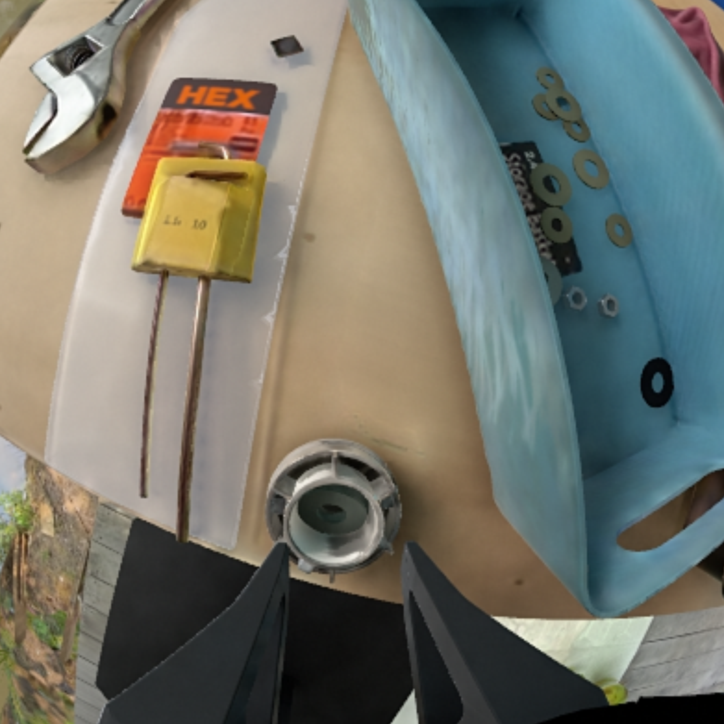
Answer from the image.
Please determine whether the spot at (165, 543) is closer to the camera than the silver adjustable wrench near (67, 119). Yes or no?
No.
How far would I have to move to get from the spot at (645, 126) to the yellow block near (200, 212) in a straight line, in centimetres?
19.9
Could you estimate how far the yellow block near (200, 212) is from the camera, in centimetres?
13.7
